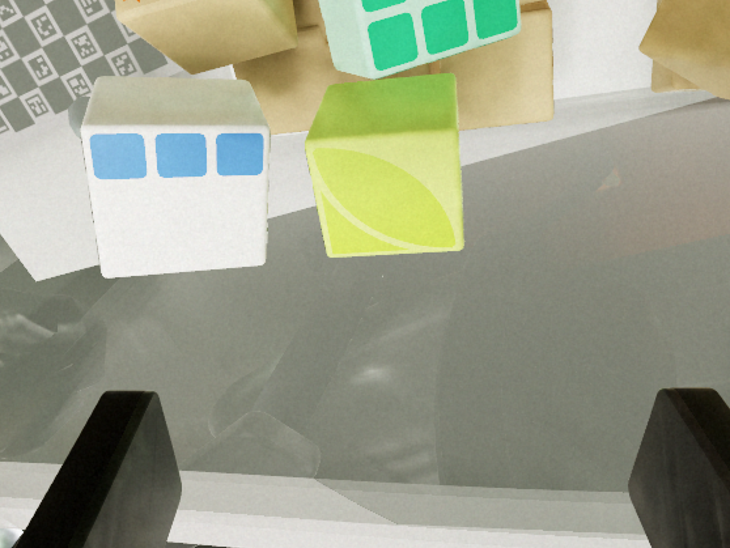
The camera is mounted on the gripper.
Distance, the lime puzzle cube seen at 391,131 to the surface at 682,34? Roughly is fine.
0.11 meters
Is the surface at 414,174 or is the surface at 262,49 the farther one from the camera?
The surface at 262,49
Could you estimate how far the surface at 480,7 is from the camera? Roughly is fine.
0.19 meters
